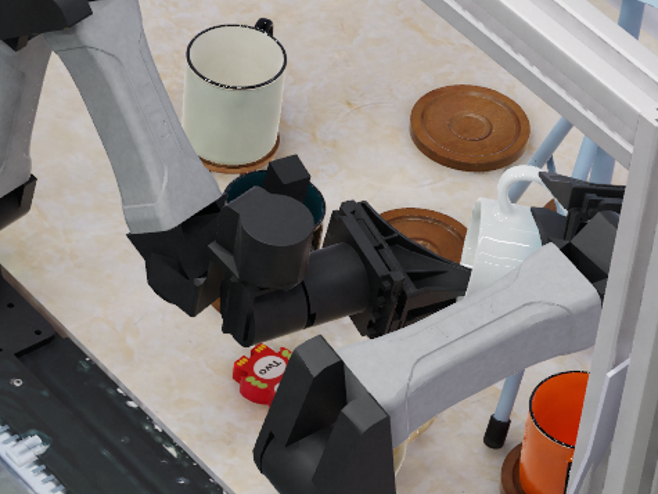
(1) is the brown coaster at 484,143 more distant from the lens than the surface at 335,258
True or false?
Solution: true
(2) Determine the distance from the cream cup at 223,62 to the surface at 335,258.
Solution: 0.49 m
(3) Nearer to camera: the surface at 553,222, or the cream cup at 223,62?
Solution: the surface at 553,222
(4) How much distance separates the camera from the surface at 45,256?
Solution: 3.17 m
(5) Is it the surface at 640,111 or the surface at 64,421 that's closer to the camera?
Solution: the surface at 640,111
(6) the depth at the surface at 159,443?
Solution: 3.01 m
